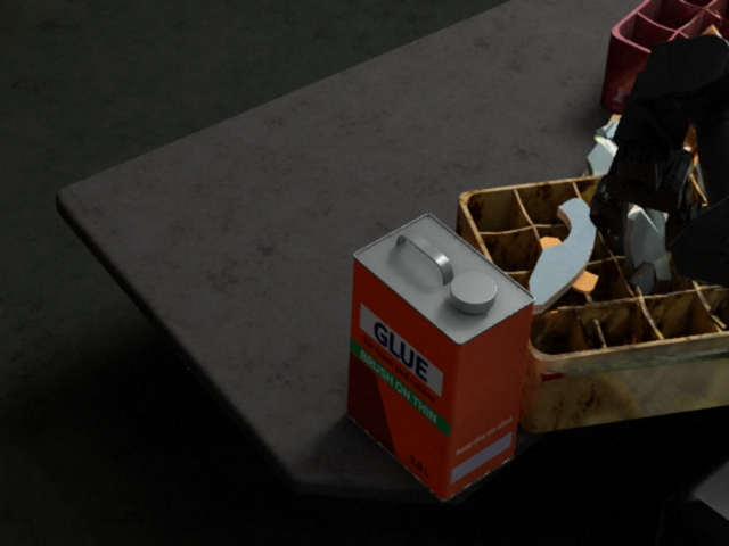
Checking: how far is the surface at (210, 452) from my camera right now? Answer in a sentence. It's 2.69m away.
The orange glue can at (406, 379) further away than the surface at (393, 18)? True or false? False
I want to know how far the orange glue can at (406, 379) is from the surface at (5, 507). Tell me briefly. 0.73m
